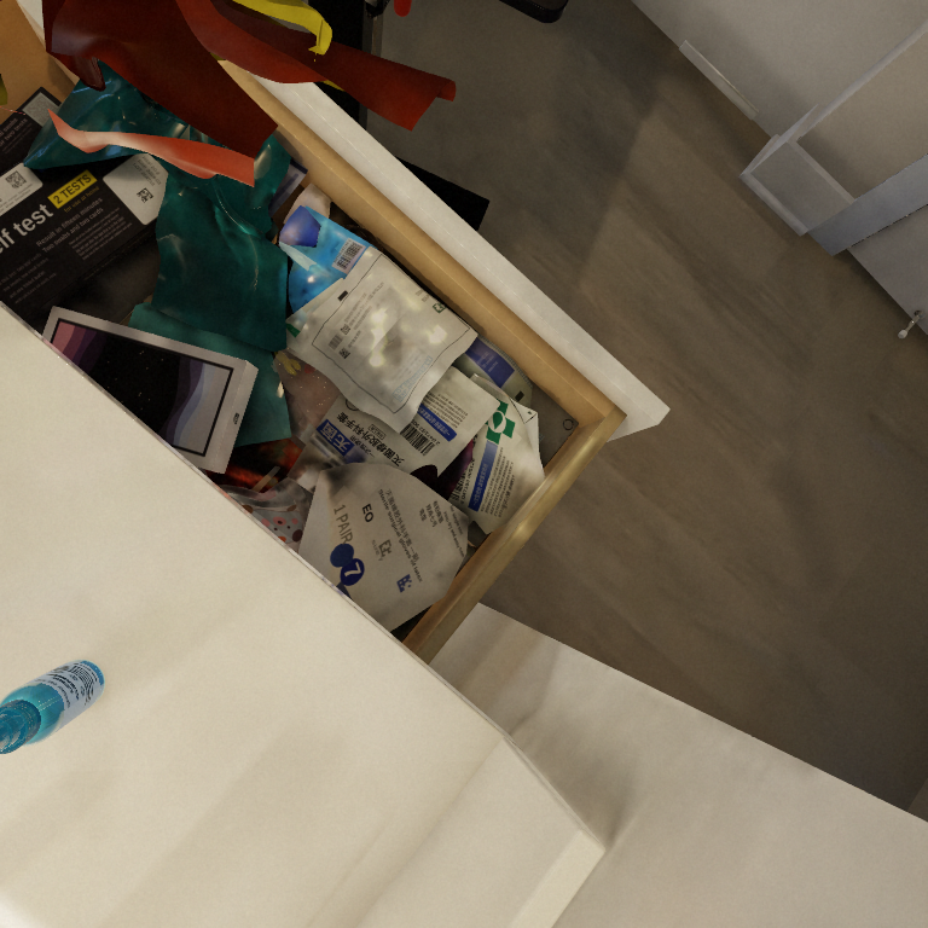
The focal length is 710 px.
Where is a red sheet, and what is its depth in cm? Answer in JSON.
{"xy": [166, 53], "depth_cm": 29.6}
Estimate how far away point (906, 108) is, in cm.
127.0
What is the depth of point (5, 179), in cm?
59.0
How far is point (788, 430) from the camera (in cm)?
159.1
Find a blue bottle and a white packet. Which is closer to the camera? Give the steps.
Blue bottle: pixel (56, 702), depth ≈ 36.6 cm
White packet: pixel (354, 343), depth ≈ 63.5 cm
Comparison: 36.6 < 63.5
Closer to the camera: blue bottle
